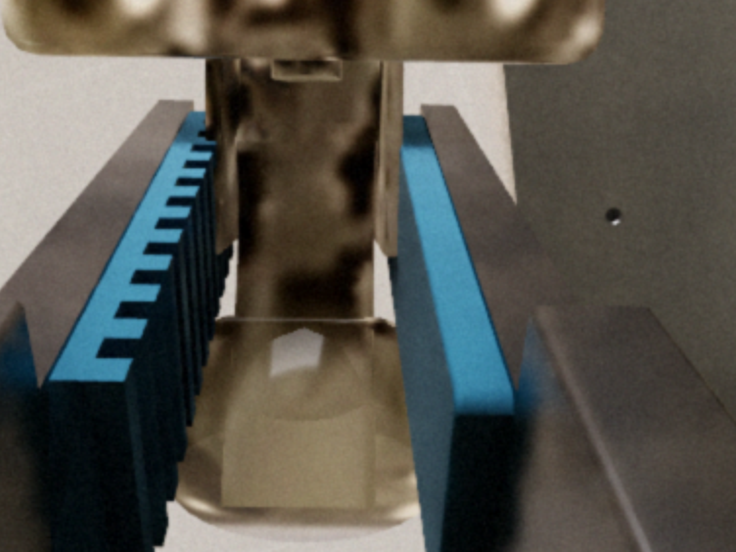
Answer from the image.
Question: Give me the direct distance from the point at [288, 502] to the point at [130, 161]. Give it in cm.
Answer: Roughly 3.5 cm in a straight line.

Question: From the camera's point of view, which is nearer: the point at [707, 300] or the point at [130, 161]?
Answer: Pretty sure it's the point at [130, 161].

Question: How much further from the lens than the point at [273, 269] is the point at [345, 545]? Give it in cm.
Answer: Something like 14.0 cm.

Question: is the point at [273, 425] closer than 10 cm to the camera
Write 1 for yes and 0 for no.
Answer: 1

